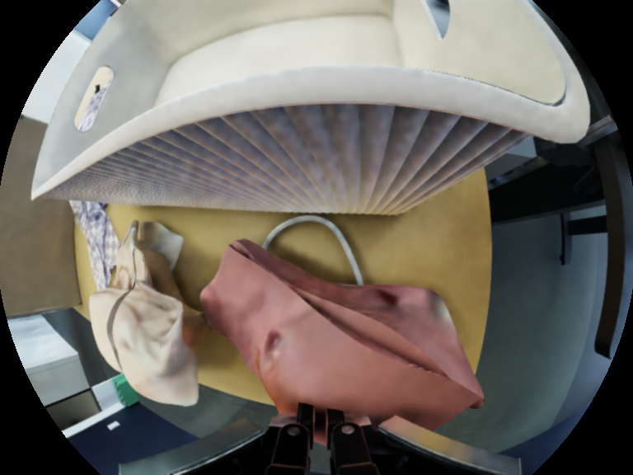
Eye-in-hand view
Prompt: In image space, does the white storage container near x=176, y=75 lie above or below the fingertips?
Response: The white storage container near x=176, y=75 appears above the fingertips in the frame.

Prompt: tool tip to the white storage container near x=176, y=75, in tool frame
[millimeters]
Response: For the jaws to reach the white storage container near x=176, y=75, they need to travel 224 mm to the left, 353 mm up and 116 mm forward.

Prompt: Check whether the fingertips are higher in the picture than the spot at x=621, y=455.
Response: Yes.

